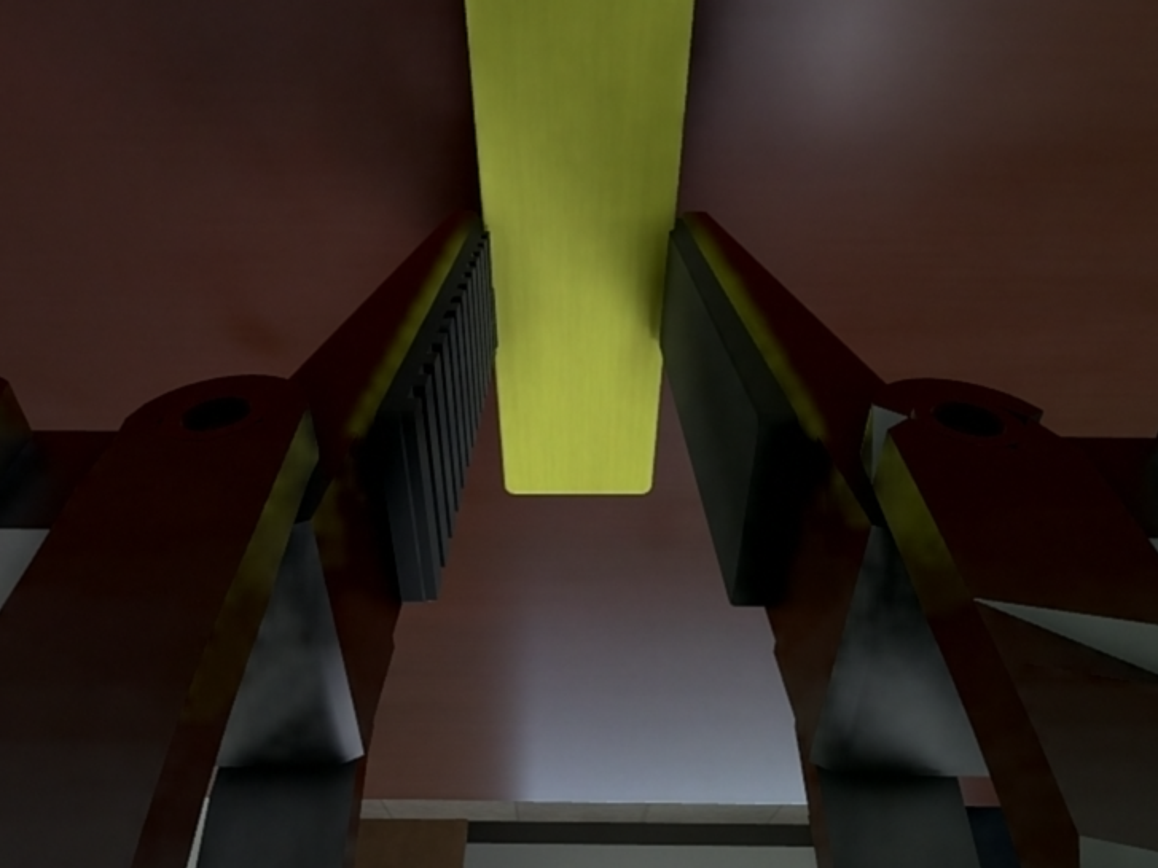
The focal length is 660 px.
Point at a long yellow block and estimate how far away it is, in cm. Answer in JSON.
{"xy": [593, 51], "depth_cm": 8.5}
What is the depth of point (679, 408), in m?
0.088
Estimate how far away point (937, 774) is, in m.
0.047
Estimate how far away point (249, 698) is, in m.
0.044
